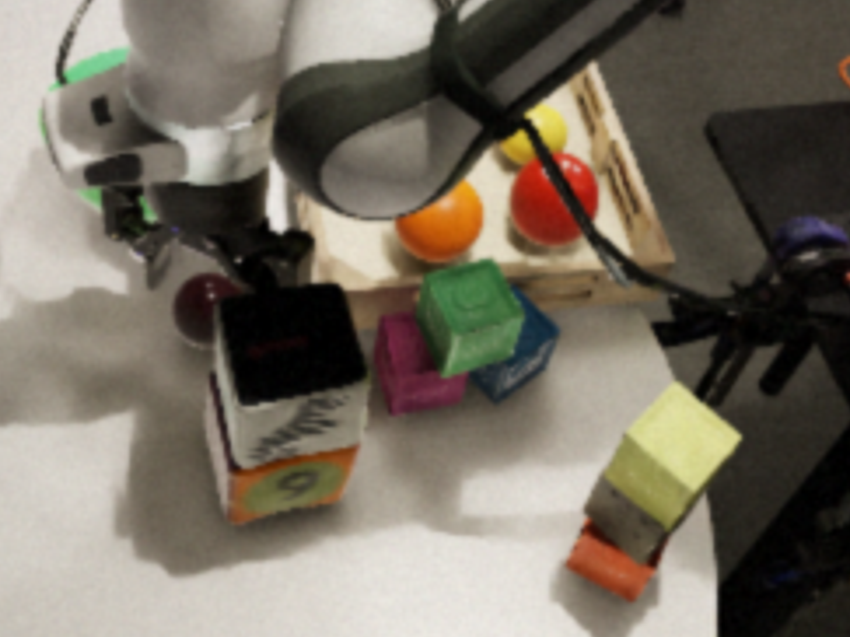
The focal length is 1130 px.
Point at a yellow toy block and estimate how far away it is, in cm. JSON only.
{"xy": [662, 456], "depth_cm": 67.2}
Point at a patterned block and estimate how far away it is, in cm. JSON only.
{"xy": [271, 488], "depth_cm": 71.5}
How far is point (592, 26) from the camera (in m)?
0.54
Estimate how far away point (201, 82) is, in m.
0.60
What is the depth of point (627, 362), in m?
0.91
